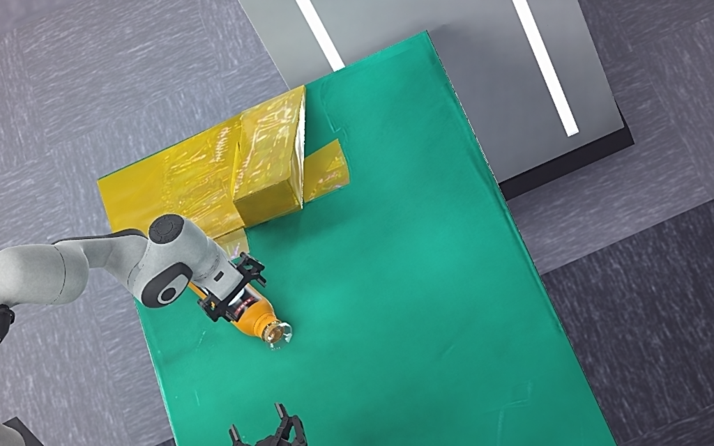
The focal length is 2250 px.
| farther from viewpoint pixel x=213, y=412 vs pixel x=484, y=128 | Pixel x=484, y=128 |
| sensor-to-pixel x=464, y=202 distance | 4.57 m |
| camera depth of pixel x=154, y=186 | 4.82 m |
